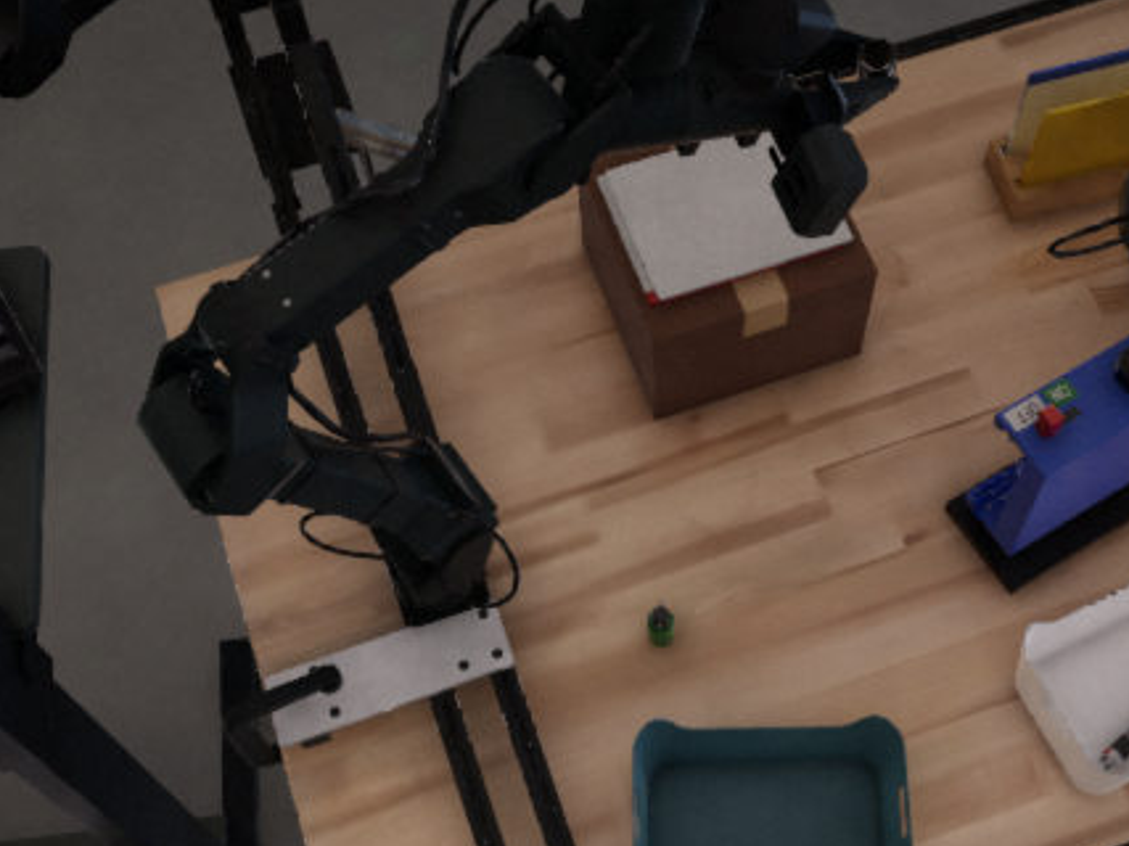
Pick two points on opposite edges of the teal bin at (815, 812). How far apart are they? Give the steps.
True size ≈ 19.7 cm
Opposite edges: (632, 820), (909, 813)
Apparent size = √((909 − 632)² + (820 − 813)²) = 277 px
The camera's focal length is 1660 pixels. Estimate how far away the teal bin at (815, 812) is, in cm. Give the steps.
Distance = focal length × true size / apparent size = 1660 × 19.7 / 277 = 118.1 cm
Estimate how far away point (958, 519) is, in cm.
131.9
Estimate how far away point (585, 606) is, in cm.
130.2
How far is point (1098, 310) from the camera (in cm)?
141.1
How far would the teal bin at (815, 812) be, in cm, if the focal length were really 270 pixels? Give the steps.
Distance = focal length × true size / apparent size = 270 × 19.7 / 277 = 19.2 cm
